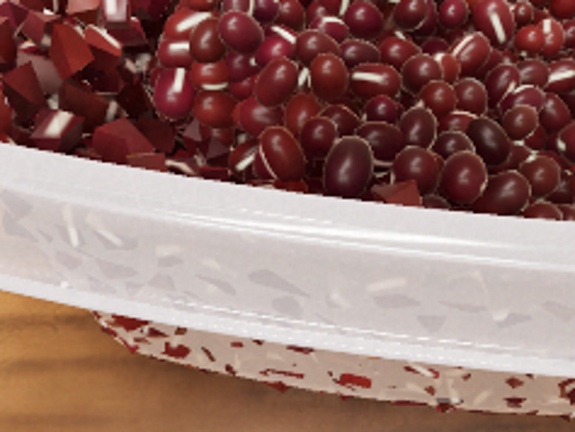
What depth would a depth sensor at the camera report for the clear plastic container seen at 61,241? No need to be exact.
I'd estimate 8 cm.
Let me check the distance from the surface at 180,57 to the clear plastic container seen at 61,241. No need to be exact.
6 cm or so.
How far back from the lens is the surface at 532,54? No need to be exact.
14 cm or so.
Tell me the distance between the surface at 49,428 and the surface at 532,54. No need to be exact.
It comes to 10 cm.
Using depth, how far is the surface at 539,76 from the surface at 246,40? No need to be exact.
I get 5 cm.
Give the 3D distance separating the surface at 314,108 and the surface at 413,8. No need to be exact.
Around 3 cm.
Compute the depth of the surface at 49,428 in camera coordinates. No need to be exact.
Estimated at 14 cm.
